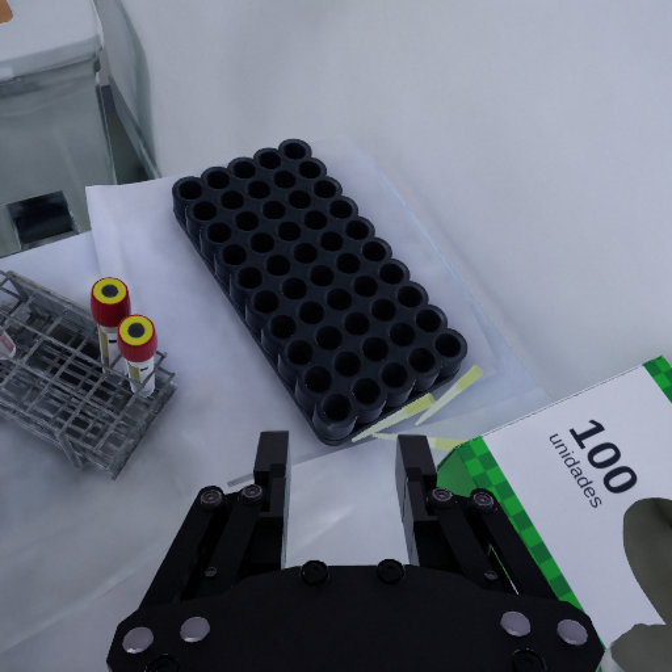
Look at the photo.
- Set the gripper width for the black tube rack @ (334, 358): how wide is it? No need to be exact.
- roughly 10 cm
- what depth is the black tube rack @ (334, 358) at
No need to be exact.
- roughly 33 cm
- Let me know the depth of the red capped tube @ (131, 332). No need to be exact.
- roughly 26 cm
